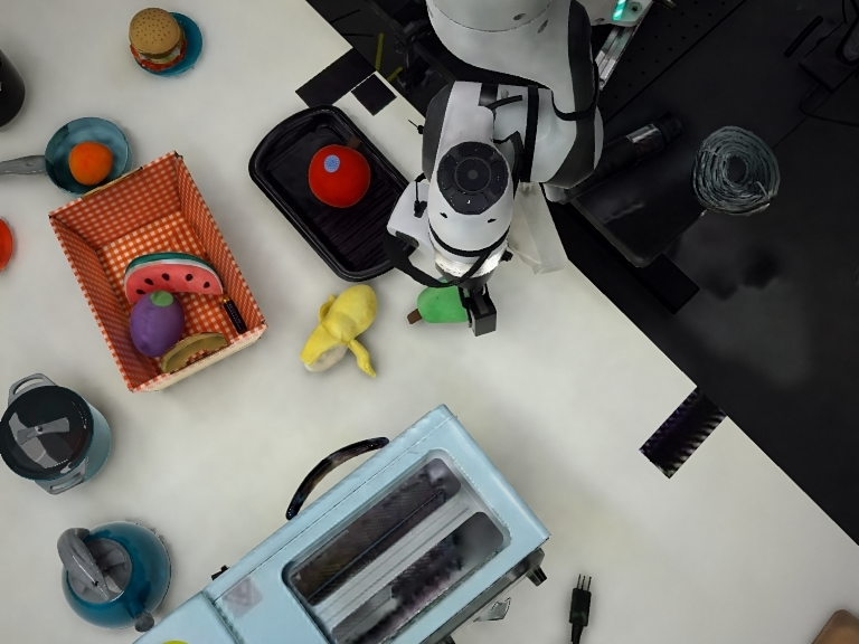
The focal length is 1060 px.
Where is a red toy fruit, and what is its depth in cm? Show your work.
Position in the image: (340, 169)
Edges: (329, 145), (349, 206)
Size in the image = √((349 - 329)² + (206 - 145)²) = 64 px
Physical size ≈ 8.3 cm
Depth = focal length × physical size / size in the image = 1060 × 8.3 / 64 = 137.5 cm
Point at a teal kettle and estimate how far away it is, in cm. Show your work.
Position in the image: (147, 555)
Edges: (61, 584), (170, 572)
Size in the image = √((170 - 61)² + (584 - 572)²) = 110 px
Physical size ≈ 12.3 cm
Depth = focal length × physical size / size in the image = 1060 × 12.3 / 110 = 118.5 cm
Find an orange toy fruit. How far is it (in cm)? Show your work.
Position in the image: (84, 157)
Edges: (69, 163), (111, 163)
Size in the image = 111 - 69 = 42 px
Physical size ≈ 5.4 cm
Depth = focal length × physical size / size in the image = 1060 × 5.4 / 42 = 136.3 cm
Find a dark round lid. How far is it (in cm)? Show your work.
Position in the image: (47, 413)
Edges: (46, 386), (46, 479)
Size in the image = 479 - 386 = 93 px
Physical size ≈ 11.2 cm
Depth = focal length × physical size / size in the image = 1060 × 11.2 / 93 = 127.7 cm
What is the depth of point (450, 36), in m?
0.874
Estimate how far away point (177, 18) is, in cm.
149.5
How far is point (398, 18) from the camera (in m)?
1.409
